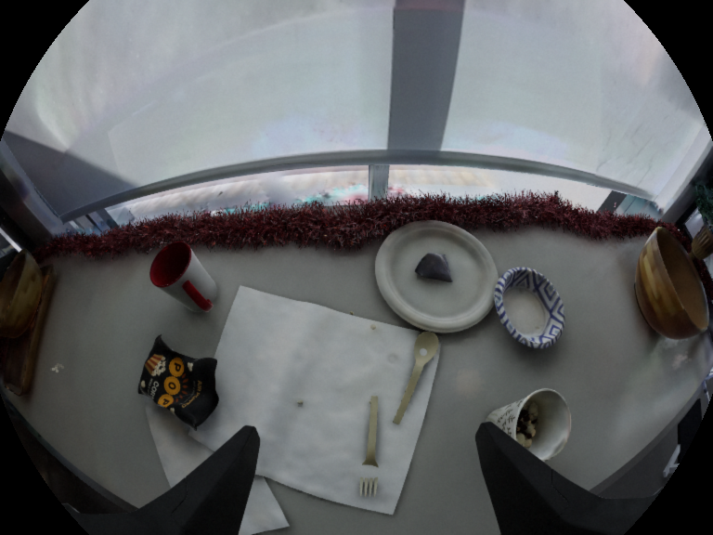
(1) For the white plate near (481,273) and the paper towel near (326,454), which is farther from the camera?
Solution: The white plate
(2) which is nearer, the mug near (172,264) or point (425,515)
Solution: Point (425,515)
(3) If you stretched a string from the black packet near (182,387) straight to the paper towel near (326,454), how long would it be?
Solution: 23.3 centimeters
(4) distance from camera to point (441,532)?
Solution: 21.7 centimeters
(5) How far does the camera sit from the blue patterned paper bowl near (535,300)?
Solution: 40.7 centimeters
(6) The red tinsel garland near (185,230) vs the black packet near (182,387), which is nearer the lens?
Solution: The black packet
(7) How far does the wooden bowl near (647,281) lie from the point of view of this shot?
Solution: 32.4 centimeters
